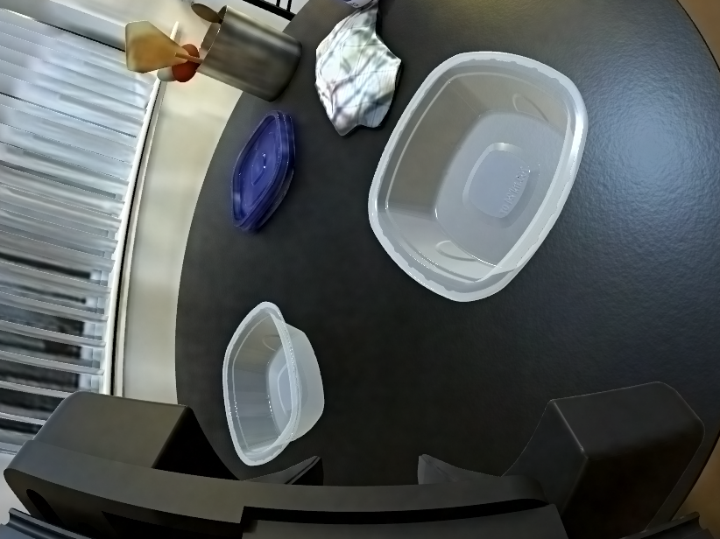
[request] So how far away from us is the white checked cloth at (368, 76) in this picture?
[reply] Approximately 47.7 cm
[request] Tell me the distance between the camera and the blue lid at (269, 167).
[reply] Approximately 65.6 cm
[request] what is distance between the surface at (284, 57) and the white checked cloth at (368, 76)
[reply] Approximately 28.2 cm
[request] Along the viewing direction, how far away is the clear lunchbox at (434, 180)?
[reply] Approximately 37.8 cm
